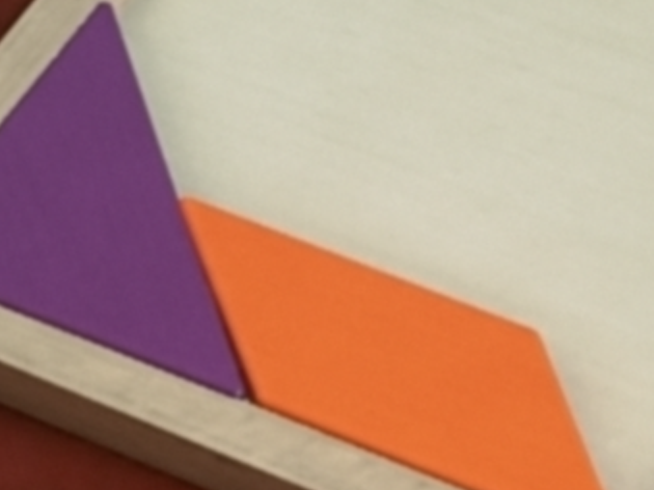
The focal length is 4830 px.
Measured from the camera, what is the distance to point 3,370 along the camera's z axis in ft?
2.554

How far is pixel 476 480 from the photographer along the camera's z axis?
753 mm

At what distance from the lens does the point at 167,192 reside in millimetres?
798

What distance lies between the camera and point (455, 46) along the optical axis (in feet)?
2.721

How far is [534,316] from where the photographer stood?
0.788 metres

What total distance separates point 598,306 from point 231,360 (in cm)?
6.2

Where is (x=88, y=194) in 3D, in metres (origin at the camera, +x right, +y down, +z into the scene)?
(-0.040, -0.008, 0.799)

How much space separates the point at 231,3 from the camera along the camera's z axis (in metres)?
0.839

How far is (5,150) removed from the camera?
31.75 inches

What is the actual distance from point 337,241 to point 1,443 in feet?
0.218

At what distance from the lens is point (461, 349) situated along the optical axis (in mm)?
771

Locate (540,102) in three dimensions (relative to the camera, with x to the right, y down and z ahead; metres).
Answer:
(0.036, -0.024, 0.819)

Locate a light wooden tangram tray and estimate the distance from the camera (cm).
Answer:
(596, 63), 82.5 cm
